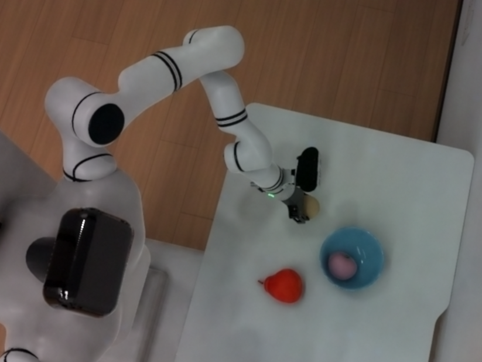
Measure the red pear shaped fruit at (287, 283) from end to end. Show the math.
Physical size ≈ 8.1 cm
Edges: (273, 298), (298, 273)
Apparent size = √((298 − 273)² + (298 − 273)²) = 35 px
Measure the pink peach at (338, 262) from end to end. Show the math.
Physical size ≈ 7.1 cm
Edges: (330, 254), (352, 276)
Apparent size = √((352 − 330)² + (276 − 254)²) = 31 px
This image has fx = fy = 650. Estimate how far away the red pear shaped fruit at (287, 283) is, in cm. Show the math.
Distance = focal length × physical size / apparent size = 650 × 8.1 / 35 = 150.4 cm
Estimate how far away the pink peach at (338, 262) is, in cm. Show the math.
Distance = focal length × physical size / apparent size = 650 × 7.1 / 31 = 148.9 cm
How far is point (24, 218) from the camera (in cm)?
102.6
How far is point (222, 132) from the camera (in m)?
2.451
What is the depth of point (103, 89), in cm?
248.5
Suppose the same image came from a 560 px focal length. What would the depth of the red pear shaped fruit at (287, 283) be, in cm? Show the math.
Distance = focal length × physical size / apparent size = 560 × 8.1 / 35 = 129.6 cm
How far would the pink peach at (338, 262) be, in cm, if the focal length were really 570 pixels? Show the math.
Distance = focal length × physical size / apparent size = 570 × 7.1 / 31 = 130.5 cm
